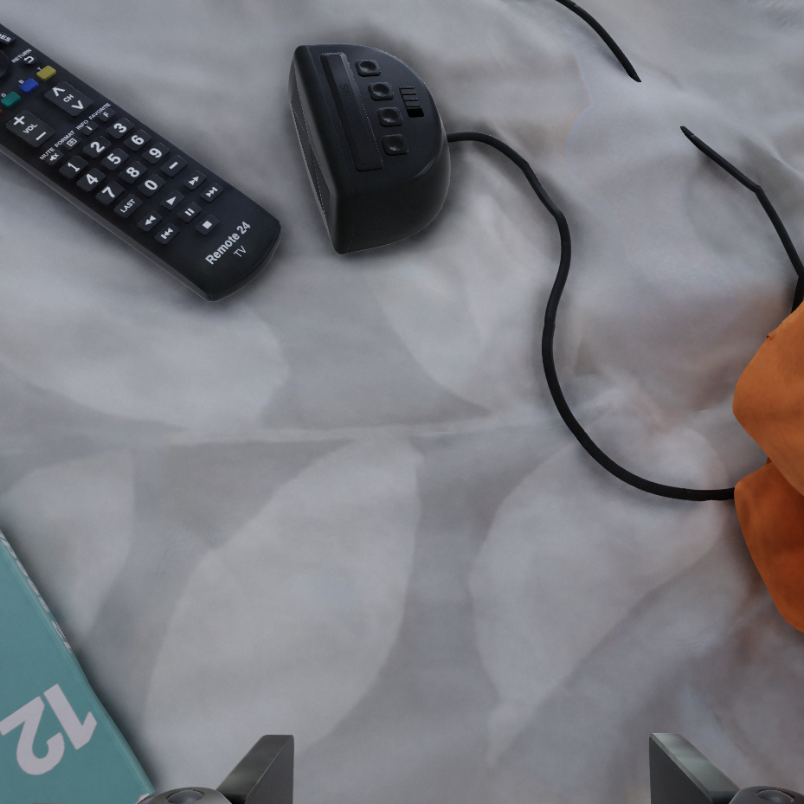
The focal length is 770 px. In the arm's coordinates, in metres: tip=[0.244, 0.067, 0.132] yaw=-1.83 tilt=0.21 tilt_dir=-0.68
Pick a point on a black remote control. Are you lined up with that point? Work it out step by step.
Black remote control: pixel (156, 209)
Spot straight below the gripper: (428, 725)
Offset right in the picture ~ -0.122 m
Offset up in the picture ~ 0.216 m
Picture right, in the arm's axes = (cos(yaw), sin(yaw)) = (cos(-1.83), sin(-1.83)) = (-0.256, -0.967)
Picture up, in the arm's axes = (-sin(yaw), cos(yaw)) = (0.967, -0.256)
Move = offset right * picture right + offset up * picture up = -0.122 * (-0.256, -0.967) + 0.216 * (0.967, -0.256) = (0.240, 0.063) m
Goal = tip + move = (0.244, 0.067) + (0.240, 0.063) = (0.484, 0.130) m
Length of the move = sqrt(0.240**2 + 0.063**2) = 0.248 m
Lined up (within 0.02 m)? 0.248 >= 0.02, so no
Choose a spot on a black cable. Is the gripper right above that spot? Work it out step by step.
Black cable: pixel (646, 487)
Spot straight below the gripper: (428, 725)
Offset right in the picture ~ 0.088 m
Offset up in the picture ~ 0.092 m
Picture right, in the arm's axes = (cos(yaw), sin(yaw)) = (cos(-1.83), sin(-1.83)) = (-0.256, -0.967)
Picture up, in the arm's axes = (-sin(yaw), cos(yaw)) = (0.967, -0.256)
Move = offset right * picture right + offset up * picture up = 0.088 * (-0.256, -0.967) + 0.092 * (0.967, -0.256) = (0.066, -0.109) m
Goal = tip + move = (0.244, 0.067) + (0.066, -0.109) = (0.310, -0.042) m
Length of the move = sqrt(0.066**2 + (-0.109)**2) = 0.127 m
Lined up (within 0.02 m)? 0.127 >= 0.02, so no
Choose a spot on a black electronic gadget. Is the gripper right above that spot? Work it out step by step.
Black electronic gadget: pixel (383, 159)
Spot straight below the gripper: (428, 725)
Offset right in the picture ~ -0.022 m
Offset up in the picture ~ 0.236 m
Picture right, in the arm's axes = (cos(yaw), sin(yaw)) = (cos(-1.83), sin(-1.83)) = (-0.256, -0.967)
Picture up, in the arm's axes = (-sin(yaw), cos(yaw)) = (0.967, -0.256)
Move = offset right * picture right + offset up * picture up = -0.022 * (-0.256, -0.967) + 0.236 * (0.967, -0.256) = (0.234, -0.039) m
Goal = tip + move = (0.244, 0.067) + (0.234, -0.039) = (0.478, 0.028) m
Length of the move = sqrt(0.234**2 + (-0.039)**2) = 0.237 m
Lined up (within 0.02 m)? 0.237 >= 0.02, so no
